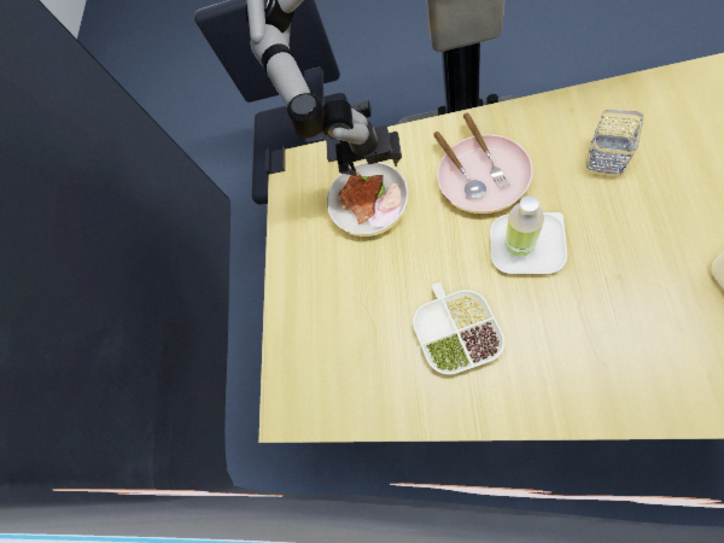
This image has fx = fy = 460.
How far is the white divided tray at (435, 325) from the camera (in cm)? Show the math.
True size ≈ 18.2 cm
Opposite edges: (438, 282), (472, 366)
Size in pixels = √((472 − 438)² + (366 − 282)²) = 91 px
Distance = focal length × true size ÷ size in pixels = 460 × 18.2 ÷ 91 = 92.0 cm
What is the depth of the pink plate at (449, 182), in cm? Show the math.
True size ≈ 20.1 cm
Opposite edges: (437, 173), (531, 173)
Size in pixels = 531 − 437 = 94 px
Distance = focal length × true size ÷ size in pixels = 460 × 20.1 ÷ 94 = 98.4 cm
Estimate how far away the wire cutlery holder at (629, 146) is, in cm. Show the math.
True size ≈ 13.1 cm
Opposite edges: (606, 174), (623, 110)
Size in pixels = √((623 − 606)² + (174 − 110)²) = 66 px
Distance = focal length × true size ÷ size in pixels = 460 × 13.1 ÷ 66 = 91.3 cm
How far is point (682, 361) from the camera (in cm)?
82.2
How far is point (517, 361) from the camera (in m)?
0.91
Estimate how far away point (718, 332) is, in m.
0.82
